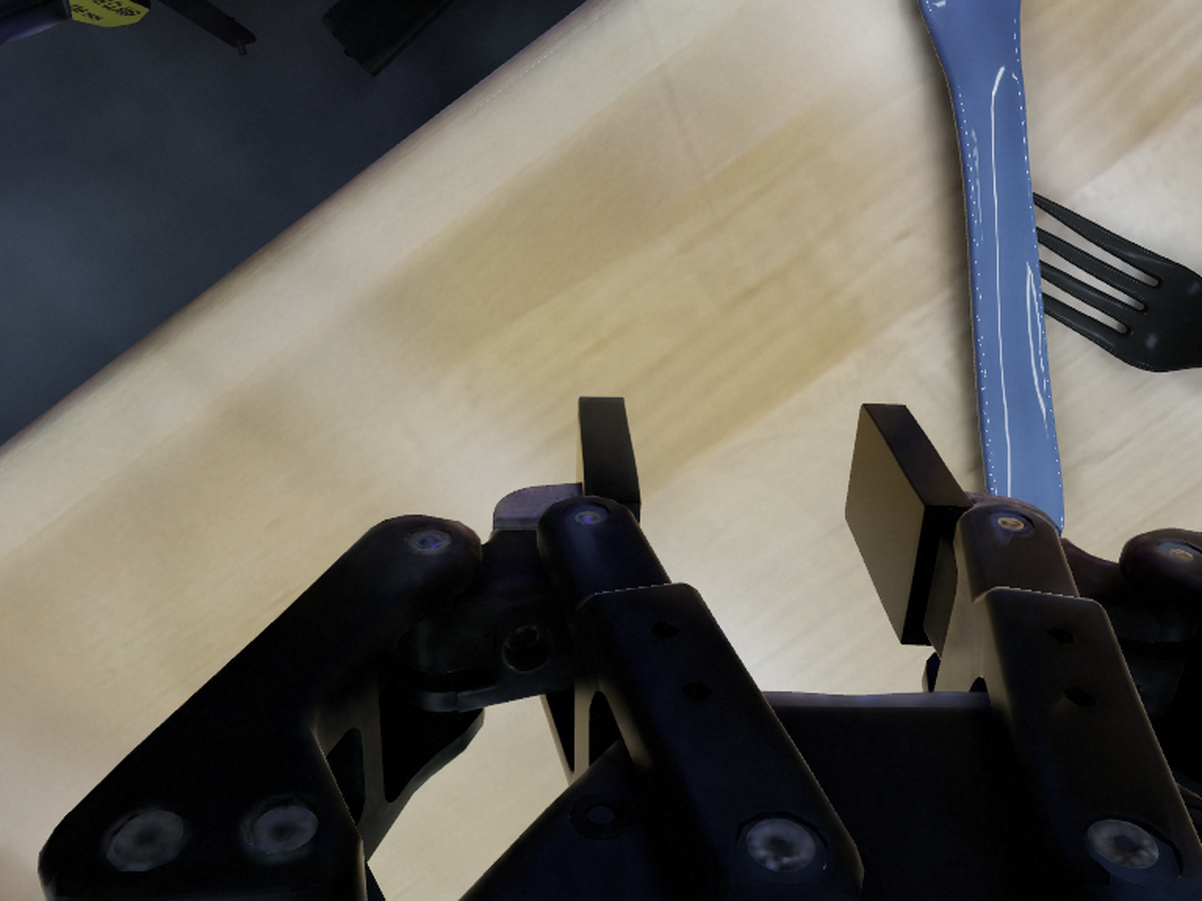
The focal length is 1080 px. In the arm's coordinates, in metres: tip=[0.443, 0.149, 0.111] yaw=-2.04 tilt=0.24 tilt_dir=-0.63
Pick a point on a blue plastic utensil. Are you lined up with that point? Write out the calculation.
Blue plastic utensil: pixel (1007, 441)
Where the gripper would land: (667, 385)
Error right in the picture ~ 0.082 m
Error up in the picture ~ -0.012 m
Picture right, in the arm's axes = (cos(yaw), sin(yaw)) = (cos(-2.04), sin(-2.04)) = (-0.452, -0.892)
Picture up, in the arm's axes = (-sin(yaw), cos(yaw)) = (0.892, -0.452)
Move = error right * picture right + error up * picture up = 0.082 * (-0.452, -0.892) + (-0.012) * (0.892, -0.452) = (-0.048, -0.068) m
Goal = tip + move = (0.443, 0.149) + (-0.048, -0.068) = (0.395, 0.081) m
Length of the move = sqrt((-0.048)**2 + (-0.068)**2) = 0.083 m
Lined up (within 0.02 m)? 0.083 >= 0.02, so no
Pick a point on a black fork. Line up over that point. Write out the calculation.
Black fork: pixel (1163, 319)
Where the gripper would land: (667, 385)
Error right in the picture ~ 0.117 m
Error up in the picture ~ 0.017 m
Picture right, in the arm's axes = (cos(yaw), sin(yaw)) = (cos(-2.04), sin(-2.04)) = (-0.452, -0.892)
Picture up, in the arm's axes = (-sin(yaw), cos(yaw)) = (0.892, -0.452)
Move = error right * picture right + error up * picture up = 0.117 * (-0.452, -0.892) + 0.017 * (0.892, -0.452) = (-0.038, -0.112) m
Goal = tip + move = (0.443, 0.149) + (-0.038, -0.112) = (0.405, 0.037) m
Length of the move = sqrt((-0.038)**2 + (-0.112)**2) = 0.118 m
Lined up already (within 0.02 m)? 0.118 >= 0.02, so no
